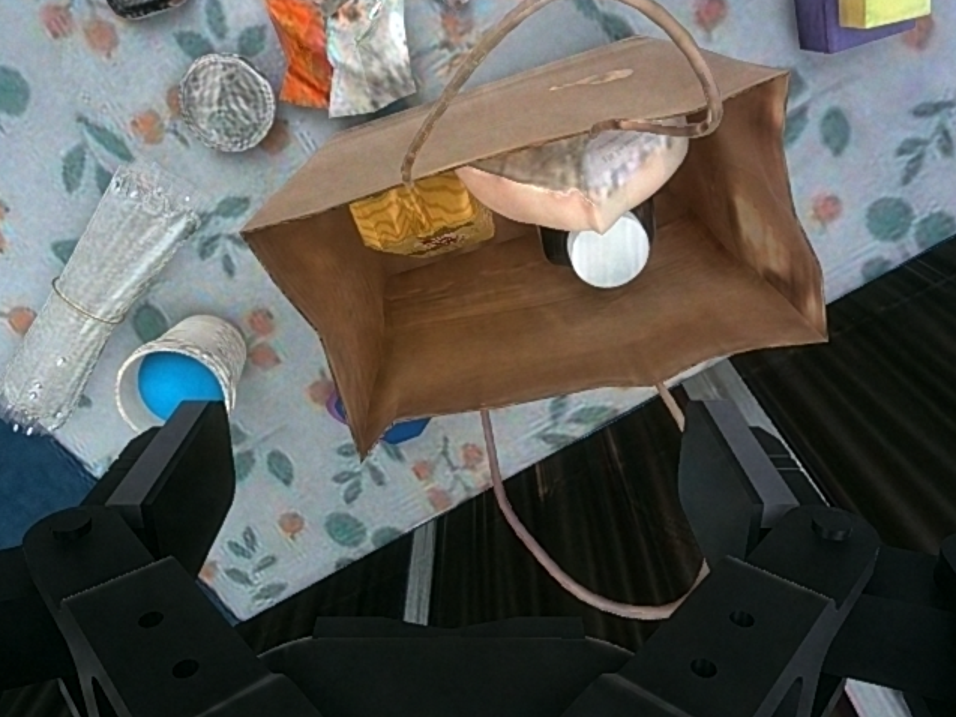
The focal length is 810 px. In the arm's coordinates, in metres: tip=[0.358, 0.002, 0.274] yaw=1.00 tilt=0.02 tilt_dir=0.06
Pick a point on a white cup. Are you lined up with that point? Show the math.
White cup: at (195, 342)
Where the gripper would land: (459, 182)
Gap right in the image ~ -0.175 m
Gap up in the image ~ -0.128 m
Image right, in the arm's axes = (cos(yaw), sin(yaw)) = (cos(1.00), sin(1.00)) = (0.540, 0.841)
Image up, in the arm's axes = (-sin(yaw), cos(yaw)) = (-0.841, 0.540)
Move = gap right * image right + gap up * image up = -0.175 * (0.540, 0.841) + (-0.128) * (-0.841, 0.540) = (0.013, -0.216) m
Target = tip + move = (0.358, 0.002) + (0.013, -0.216) = (0.371, -0.214) m
Length of the move = sqrt(0.013**2 + (-0.216)**2) = 0.216 m
Lined up (within 0.02 m)? 0.216 >= 0.02, so no
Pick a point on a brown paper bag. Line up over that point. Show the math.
Brown paper bag: at (728, 252)
Where the gripper would land: (459, 182)
Gap right in the image ~ 0.143 m
Gap up in the image ~ -0.047 m
Image right, in the arm's axes = (cos(yaw), sin(yaw)) = (cos(1.00), sin(1.00)) = (0.540, 0.841)
Image up, in the arm's axes = (-sin(yaw), cos(yaw)) = (-0.841, 0.540)
Move = gap right * image right + gap up * image up = 0.143 * (0.540, 0.841) + (-0.047) * (-0.841, 0.540) = (0.117, 0.095) m
Target = tip + move = (0.358, 0.002) + (0.117, 0.095) = (0.475, 0.097) m
Length of the move = sqrt(0.117**2 + 0.095**2) = 0.151 m
Already lined up (within 0.02 m)? 0.151 >= 0.02, so no
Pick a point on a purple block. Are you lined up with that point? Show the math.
Purple block: at (811, 26)
Where the gripper would land: (459, 182)
Gap right in the image ~ 0.214 m
Gap up in the image ~ 0.061 m
Image right, in the arm's axes = (cos(yaw), sin(yaw)) = (cos(1.00), sin(1.00)) = (0.540, 0.841)
Image up, in the arm's axes = (-sin(yaw), cos(yaw)) = (-0.841, 0.540)
Move = gap right * image right + gap up * image up = 0.214 * (0.540, 0.841) + 0.061 * (-0.841, 0.540) = (0.064, 0.213) m
Target = tip + move = (0.358, 0.002) + (0.064, 0.213) = (0.422, 0.215) m
Length of the move = sqrt(0.064**2 + 0.213**2) = 0.222 m
Lined up (within 0.02 m)? 0.222 >= 0.02, so no
